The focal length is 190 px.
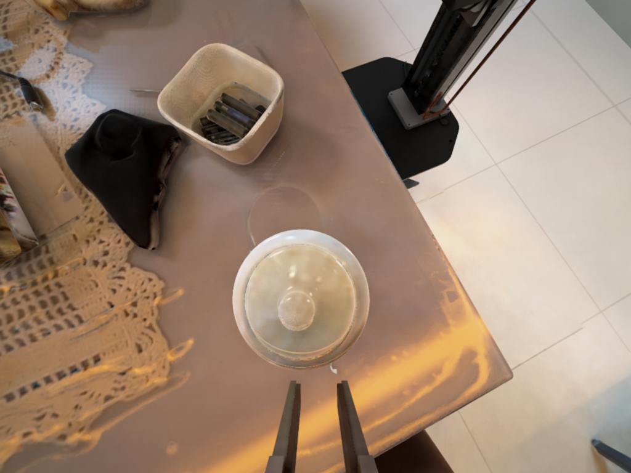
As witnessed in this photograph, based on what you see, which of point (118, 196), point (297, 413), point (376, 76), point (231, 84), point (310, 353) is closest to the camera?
point (310, 353)

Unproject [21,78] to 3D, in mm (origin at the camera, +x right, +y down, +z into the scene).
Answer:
(-307, -165, 196)

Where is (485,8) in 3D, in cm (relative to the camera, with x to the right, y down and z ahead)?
(36.5, -48.8, 40.2)

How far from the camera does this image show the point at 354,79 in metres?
0.766

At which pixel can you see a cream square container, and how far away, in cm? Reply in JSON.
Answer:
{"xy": [210, 77], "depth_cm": 17.8}

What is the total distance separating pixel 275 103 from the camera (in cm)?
15.5

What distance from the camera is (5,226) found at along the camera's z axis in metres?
0.152

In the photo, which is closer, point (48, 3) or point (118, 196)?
point (118, 196)

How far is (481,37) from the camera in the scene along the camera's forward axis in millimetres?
471

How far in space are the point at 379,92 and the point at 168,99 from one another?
2.787 ft

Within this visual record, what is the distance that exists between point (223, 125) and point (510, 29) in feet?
2.410

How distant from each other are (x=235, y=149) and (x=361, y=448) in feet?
0.638

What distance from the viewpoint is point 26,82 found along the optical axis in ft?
0.644

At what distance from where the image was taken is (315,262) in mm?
78

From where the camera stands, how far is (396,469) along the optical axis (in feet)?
0.721

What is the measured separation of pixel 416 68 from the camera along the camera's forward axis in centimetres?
63.8

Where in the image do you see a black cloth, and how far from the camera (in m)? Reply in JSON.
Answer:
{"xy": [116, 177], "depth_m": 0.163}

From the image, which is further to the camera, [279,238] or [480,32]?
[480,32]

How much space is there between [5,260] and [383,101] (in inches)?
38.08
